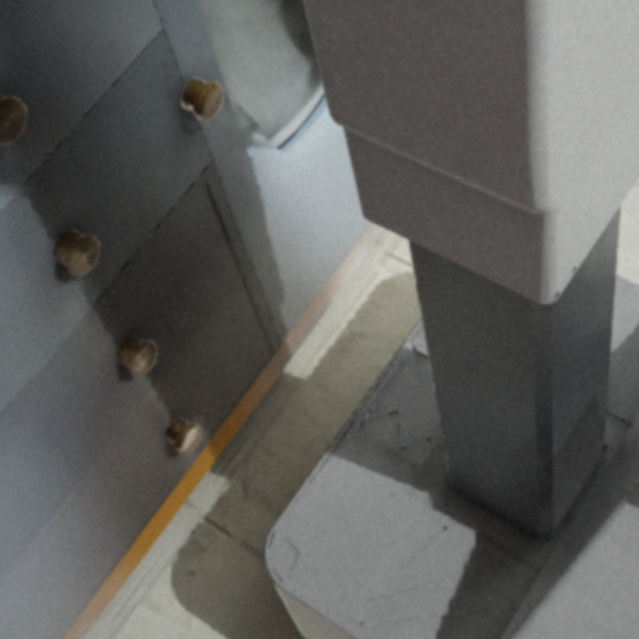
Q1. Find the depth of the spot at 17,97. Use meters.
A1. about 0.99 meters

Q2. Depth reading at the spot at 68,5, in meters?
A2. about 0.99 meters

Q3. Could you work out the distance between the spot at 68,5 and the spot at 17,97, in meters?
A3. about 0.08 meters

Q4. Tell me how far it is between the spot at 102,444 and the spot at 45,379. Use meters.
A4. about 0.17 meters

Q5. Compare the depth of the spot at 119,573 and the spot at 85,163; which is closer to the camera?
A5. the spot at 85,163

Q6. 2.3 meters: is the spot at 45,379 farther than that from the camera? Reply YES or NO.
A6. NO

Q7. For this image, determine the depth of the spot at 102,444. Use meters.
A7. about 1.35 meters

